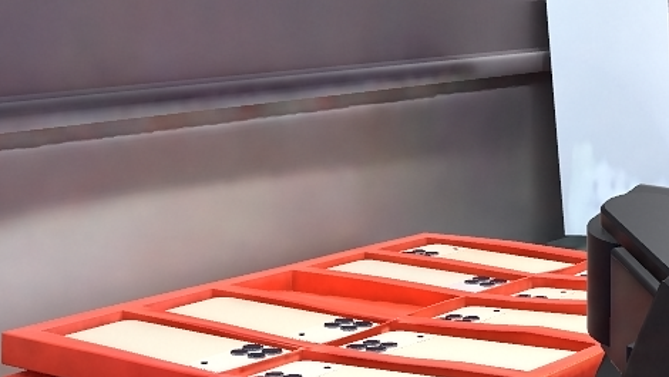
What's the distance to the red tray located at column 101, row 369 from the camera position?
about 1.10 m
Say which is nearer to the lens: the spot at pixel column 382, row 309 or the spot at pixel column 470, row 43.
the spot at pixel column 382, row 309
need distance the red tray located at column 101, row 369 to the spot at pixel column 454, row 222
about 0.72 m
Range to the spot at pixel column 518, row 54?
about 1.79 m
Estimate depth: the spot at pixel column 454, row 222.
about 1.76 m
